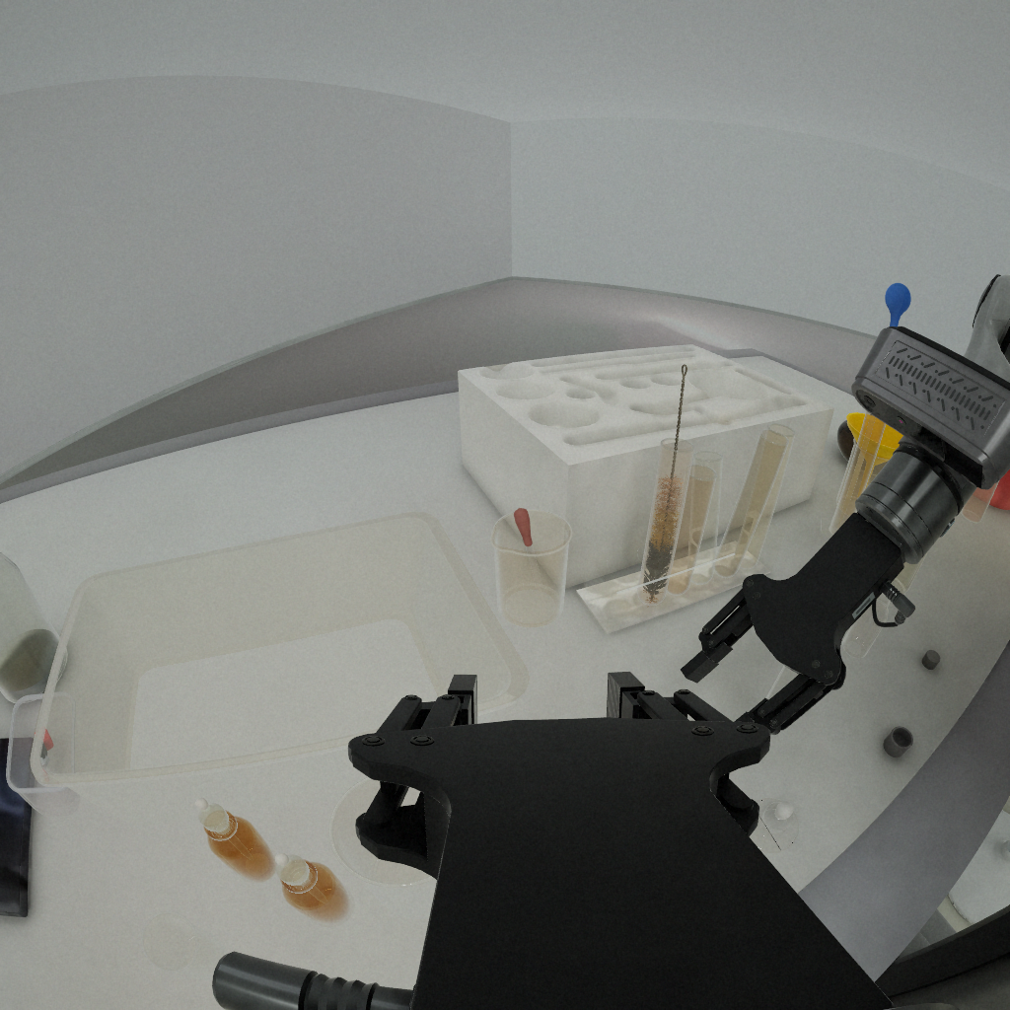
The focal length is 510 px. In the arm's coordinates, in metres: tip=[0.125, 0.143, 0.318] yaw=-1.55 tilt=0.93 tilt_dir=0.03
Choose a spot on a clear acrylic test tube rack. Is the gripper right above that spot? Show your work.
Clear acrylic test tube rack: at (605, 605)
Spot straight below the gripper: (526, 881)
Offset right in the picture ≈ 0.079 m
Offset up in the picture ≈ 0.245 m
Picture right, in the arm's axes = (cos(yaw), sin(yaw)) = (cos(-1.55), sin(-1.55)) = (0.021, -1.000)
Picture up, in the arm's axes = (-sin(yaw), cos(yaw)) = (1.000, 0.021)
Move = offset right * picture right + offset up * picture up = 0.079 * (0.021, -1.000) + 0.245 * (1.000, 0.021) = (0.247, -0.074) m
Target = tip + move = (0.125, 0.143) + (0.247, -0.074) = (0.372, 0.069) m
Length of the move = sqrt(0.247^2 + (-0.074)^2) = 0.258 m
Lined up (within 0.02 m)? 0.258 >= 0.02, so no
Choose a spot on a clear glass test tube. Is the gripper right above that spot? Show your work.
Clear glass test tube: at (773, 442)
Spot straight below the gripper: (526, 881)
Offset right in the picture ≈ 0.238 m
Offset up in the picture ≈ 0.296 m
Picture right, in the arm's axes = (cos(yaw), sin(yaw)) = (cos(-1.55), sin(-1.55)) = (0.021, -1.000)
Picture up, in the arm's axes = (-sin(yaw), cos(yaw)) = (1.000, 0.021)
Move = offset right * picture right + offset up * picture up = 0.238 * (0.021, -1.000) + 0.296 * (1.000, 0.021) = (0.301, -0.232) m
Target = tip + move = (0.125, 0.143) + (0.301, -0.232) = (0.426, -0.089) m
Length of the move = sqrt(0.301^2 + (-0.232)^2) = 0.380 m
Lined up (within 0.02 m)? 0.380 >= 0.02, so no
